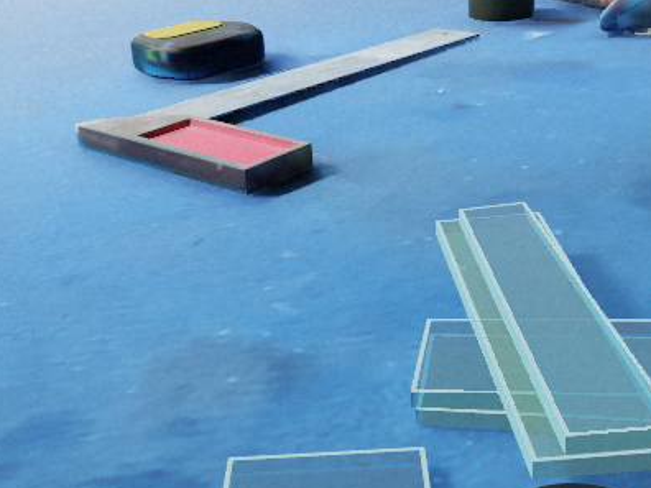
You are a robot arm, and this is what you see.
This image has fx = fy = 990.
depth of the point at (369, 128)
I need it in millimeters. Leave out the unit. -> 513
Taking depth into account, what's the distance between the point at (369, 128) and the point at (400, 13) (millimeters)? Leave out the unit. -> 302
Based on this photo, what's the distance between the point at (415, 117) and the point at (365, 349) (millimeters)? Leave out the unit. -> 245
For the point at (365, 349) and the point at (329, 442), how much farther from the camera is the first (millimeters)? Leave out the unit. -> 44
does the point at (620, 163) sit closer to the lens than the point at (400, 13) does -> yes
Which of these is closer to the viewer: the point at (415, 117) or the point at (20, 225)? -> point at (20, 225)
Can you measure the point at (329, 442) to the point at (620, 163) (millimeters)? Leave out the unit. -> 242
